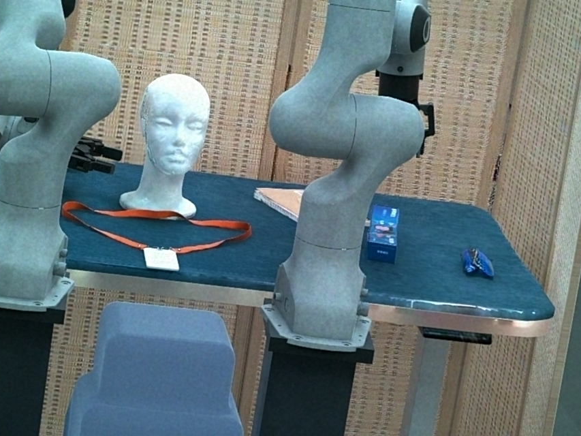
how far away is the spot at pixel [344, 197] from the blue snack packet near [473, 266]
[cm] Number only.
63
If I'm looking through this camera, how far away is the white badge near [165, 261], in cm? Number only.
399
Which of the two, the orange lanyard near [141, 212] or the spot at pixel [37, 291], is further from the camera?
orange lanyard near [141, 212]
Along the viewing direction, how far away is the blue snack packet near [473, 266], in cm? Number only.
422
Depth of the spot at pixel [142, 200] from the viewer, in cm? Number only.
429
